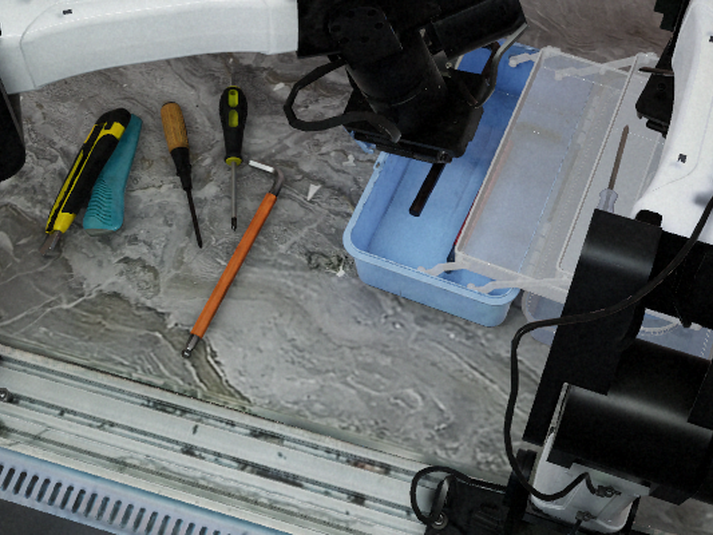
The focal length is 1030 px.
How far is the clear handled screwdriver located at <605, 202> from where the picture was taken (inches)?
Approximately 32.7 inches
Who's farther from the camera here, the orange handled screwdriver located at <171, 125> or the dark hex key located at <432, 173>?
The orange handled screwdriver
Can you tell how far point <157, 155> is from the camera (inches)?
Approximately 40.1 inches
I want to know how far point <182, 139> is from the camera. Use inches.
Approximately 39.5 inches
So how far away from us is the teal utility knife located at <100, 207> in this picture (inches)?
Approximately 38.4 inches
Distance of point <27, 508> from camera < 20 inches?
No
